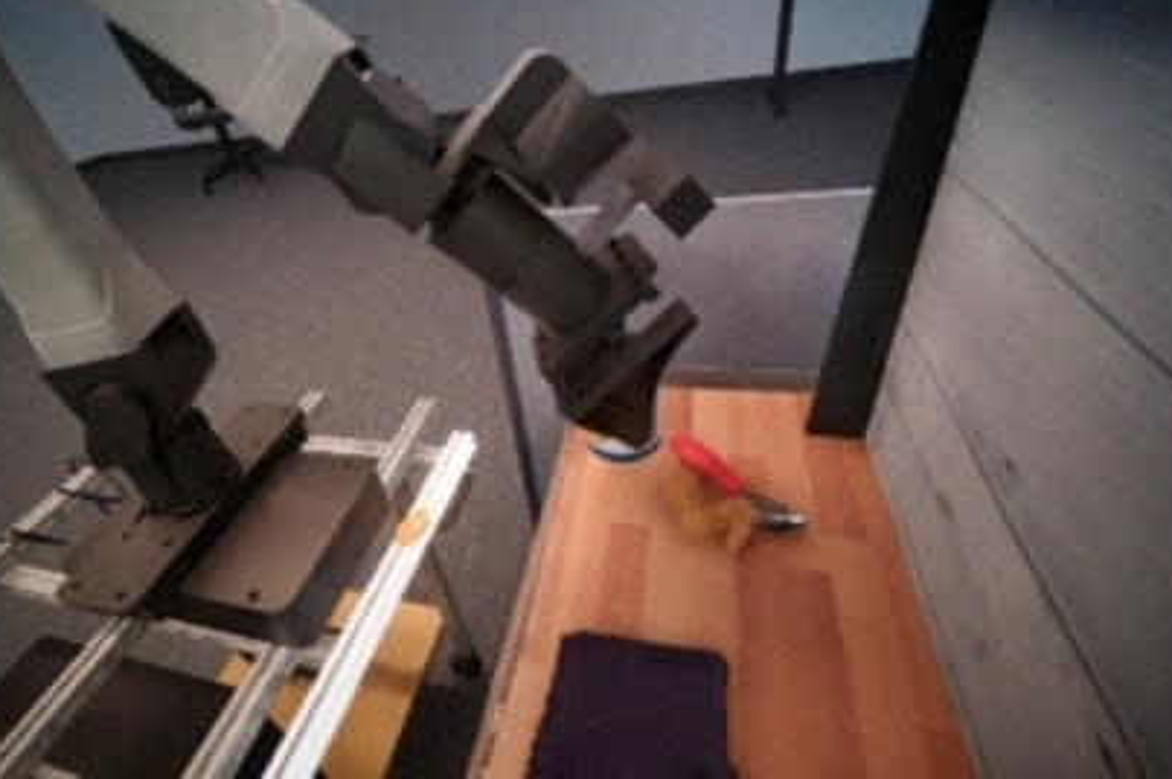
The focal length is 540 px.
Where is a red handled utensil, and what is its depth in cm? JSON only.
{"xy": [713, 466], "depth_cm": 43.0}
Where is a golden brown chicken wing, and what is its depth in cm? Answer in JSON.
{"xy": [687, 510], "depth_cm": 39.6}
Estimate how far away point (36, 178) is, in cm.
27.6
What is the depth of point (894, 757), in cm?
27.8
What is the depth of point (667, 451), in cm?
47.1
